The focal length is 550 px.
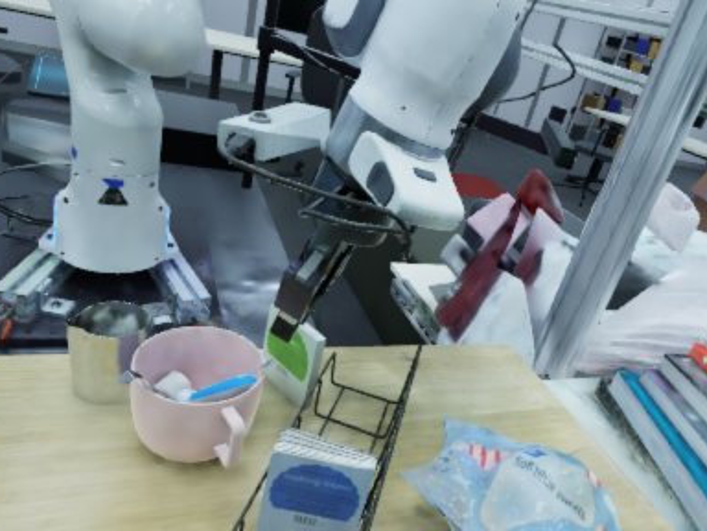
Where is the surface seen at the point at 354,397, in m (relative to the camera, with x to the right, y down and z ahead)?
(0.002, 0.166, 0.693)

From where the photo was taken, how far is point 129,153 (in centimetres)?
73.6

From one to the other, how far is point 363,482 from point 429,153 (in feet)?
0.90

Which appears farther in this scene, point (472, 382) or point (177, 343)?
point (472, 382)

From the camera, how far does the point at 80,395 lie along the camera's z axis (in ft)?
1.97

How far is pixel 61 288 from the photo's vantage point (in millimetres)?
830

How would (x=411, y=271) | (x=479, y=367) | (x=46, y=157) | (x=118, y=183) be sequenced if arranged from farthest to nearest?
(x=411, y=271) → (x=46, y=157) → (x=479, y=367) → (x=118, y=183)

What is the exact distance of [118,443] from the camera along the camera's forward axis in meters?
0.56

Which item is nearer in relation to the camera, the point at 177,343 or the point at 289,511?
the point at 289,511

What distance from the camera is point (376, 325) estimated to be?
2231 mm

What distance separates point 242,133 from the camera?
1.267ft

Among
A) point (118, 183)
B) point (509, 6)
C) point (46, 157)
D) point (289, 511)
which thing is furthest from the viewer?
point (46, 157)

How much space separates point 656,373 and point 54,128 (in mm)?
1376

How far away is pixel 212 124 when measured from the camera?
57.81 inches

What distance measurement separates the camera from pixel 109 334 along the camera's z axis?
0.64m

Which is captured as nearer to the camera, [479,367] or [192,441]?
[192,441]

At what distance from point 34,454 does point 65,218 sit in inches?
14.04

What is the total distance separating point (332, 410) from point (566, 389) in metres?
0.45

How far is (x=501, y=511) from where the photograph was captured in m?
0.49

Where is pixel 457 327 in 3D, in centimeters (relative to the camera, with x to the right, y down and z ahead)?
(20.1, 11.9, 104.7)

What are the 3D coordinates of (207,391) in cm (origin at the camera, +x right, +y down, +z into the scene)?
(-14.4, 12.5, 55.6)

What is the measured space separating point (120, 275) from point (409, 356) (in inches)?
18.64

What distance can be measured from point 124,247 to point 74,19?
0.954 feet
